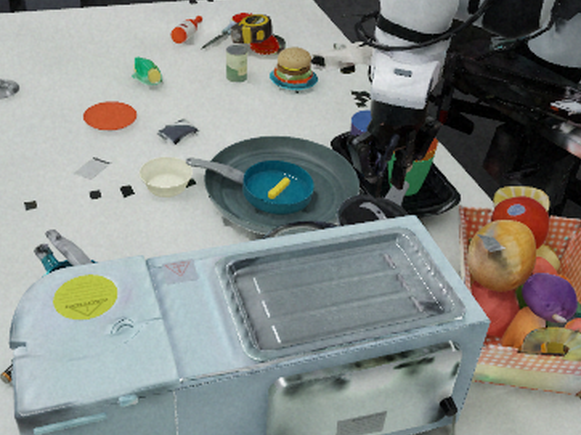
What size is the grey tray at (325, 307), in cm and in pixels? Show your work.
Physical size ≈ 22.8 cm
Edge pixels: (229, 312), (437, 267)
Apparent size = √((437 − 229)² + (312 − 267)²) = 213 px
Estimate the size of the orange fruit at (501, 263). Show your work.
Physical size ≈ 8.9 cm
Edge pixels: (501, 220), (501, 291)
Apparent size = 291 − 220 = 71 px
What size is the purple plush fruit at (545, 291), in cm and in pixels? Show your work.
Physical size ≈ 7.0 cm
Edge pixels: (529, 276), (571, 317)
Apparent size = √((571 − 529)² + (317 − 276)²) = 59 px
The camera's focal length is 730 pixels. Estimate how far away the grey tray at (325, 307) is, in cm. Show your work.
Depth = focal length × physical size ÷ apparent size = 730 × 22.8 ÷ 213 = 78.1 cm
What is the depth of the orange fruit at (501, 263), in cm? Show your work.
Depth = focal length × physical size ÷ apparent size = 730 × 8.9 ÷ 71 = 91.5 cm
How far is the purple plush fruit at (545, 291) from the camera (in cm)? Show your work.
Depth = focal length × physical size ÷ apparent size = 730 × 7.0 ÷ 59 = 86.6 cm
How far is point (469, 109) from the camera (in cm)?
146.4
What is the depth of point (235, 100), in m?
1.416
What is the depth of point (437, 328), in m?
0.716
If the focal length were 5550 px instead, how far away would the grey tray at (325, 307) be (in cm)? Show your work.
Depth = focal length × physical size ÷ apparent size = 5550 × 22.8 ÷ 213 = 594.1 cm
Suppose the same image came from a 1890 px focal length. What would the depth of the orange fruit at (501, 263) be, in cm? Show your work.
Depth = focal length × physical size ÷ apparent size = 1890 × 8.9 ÷ 71 = 236.9 cm
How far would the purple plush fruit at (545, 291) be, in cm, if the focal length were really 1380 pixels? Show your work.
Depth = focal length × physical size ÷ apparent size = 1380 × 7.0 ÷ 59 = 163.7 cm
